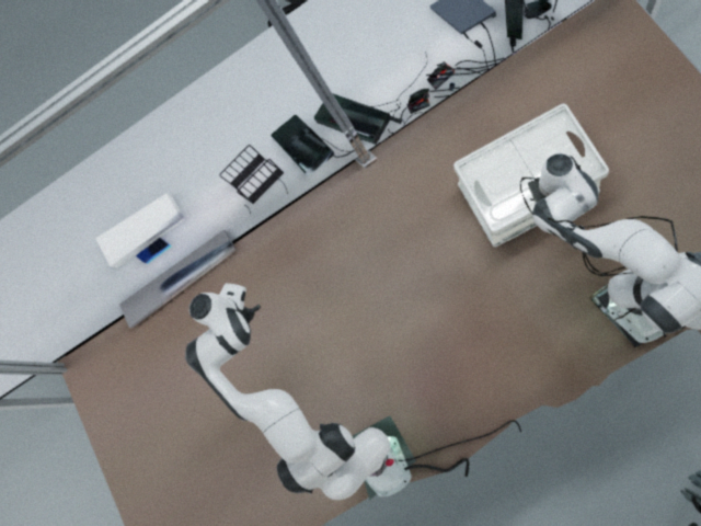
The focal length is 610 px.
Estimate depth: the blue-grey square slab at [455, 11].
a) 14 ft
b) 5 ft
c) 8 ft
Answer: c
Tell me the distance between the small blue-black box at [160, 242] and the big adapter at [515, 11].
a) 11 ft
b) 4 ft
c) 8 ft
d) 6 ft
Answer: d
What's the camera's distance to the small blue-black box at [160, 242]?
a) 31 ft
b) 8 ft
c) 58 ft
d) 16 ft
Answer: b
Between point [85, 259] and point [535, 322], which is nearer the lens?
a) point [85, 259]
b) point [535, 322]
Answer: b
If I drew a straight line from the black wire rack at [238, 181] to the blue-grey square slab at [455, 11], how long would it be?
a) 2 ft
b) 4 ft
c) 1 ft
Answer: b
how far is it point [589, 107] to the long grey box at [154, 293]
a) 4 ft
b) 3 ft
c) 6 ft
Answer: c
